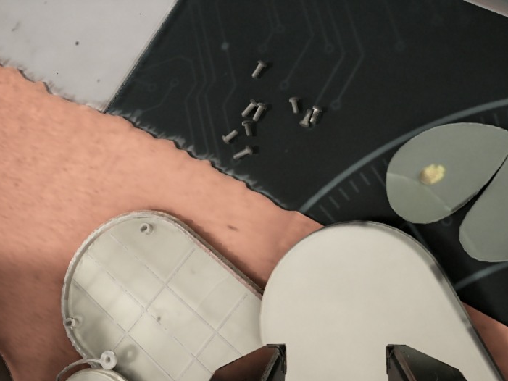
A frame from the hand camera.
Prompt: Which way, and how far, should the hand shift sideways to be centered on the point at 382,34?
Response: Right 1.8 cm.

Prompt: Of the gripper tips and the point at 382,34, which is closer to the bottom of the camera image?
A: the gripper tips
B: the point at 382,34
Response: A

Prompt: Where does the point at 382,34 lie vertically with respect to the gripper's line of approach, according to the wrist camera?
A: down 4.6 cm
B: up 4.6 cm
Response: B

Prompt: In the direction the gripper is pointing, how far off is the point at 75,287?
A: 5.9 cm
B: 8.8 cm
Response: B

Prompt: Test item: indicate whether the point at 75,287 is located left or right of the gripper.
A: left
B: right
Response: A

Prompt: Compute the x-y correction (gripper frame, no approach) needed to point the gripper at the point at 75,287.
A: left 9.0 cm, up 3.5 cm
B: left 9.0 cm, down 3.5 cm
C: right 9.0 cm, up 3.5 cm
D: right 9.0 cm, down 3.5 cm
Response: B

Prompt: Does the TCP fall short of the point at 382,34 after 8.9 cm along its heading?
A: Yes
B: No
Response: A

